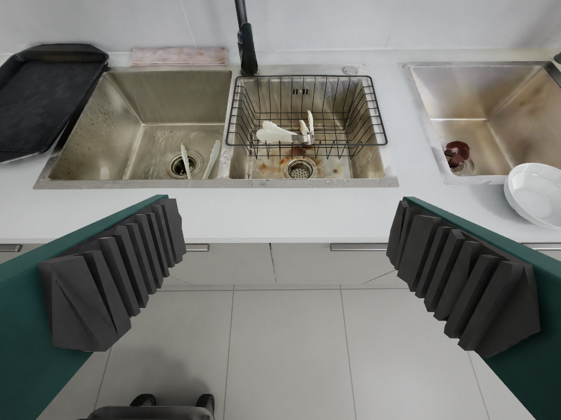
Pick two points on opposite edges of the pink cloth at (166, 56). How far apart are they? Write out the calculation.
True span ≈ 27.7 cm
Opposite edges: (132, 57), (226, 56)
Span in pixels = √((226 − 132)² + (57 − 56)²) = 94 px
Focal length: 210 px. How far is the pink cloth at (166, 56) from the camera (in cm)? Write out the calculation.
Distance = focal length × true span / span in pixels = 210 × 27.7 / 94 = 61.9 cm
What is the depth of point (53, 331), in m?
0.038
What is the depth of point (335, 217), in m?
0.409
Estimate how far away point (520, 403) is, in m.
0.967
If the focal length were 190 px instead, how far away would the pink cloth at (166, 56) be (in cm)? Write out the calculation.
Distance = focal length × true span / span in pixels = 190 × 27.7 / 94 = 56.0 cm
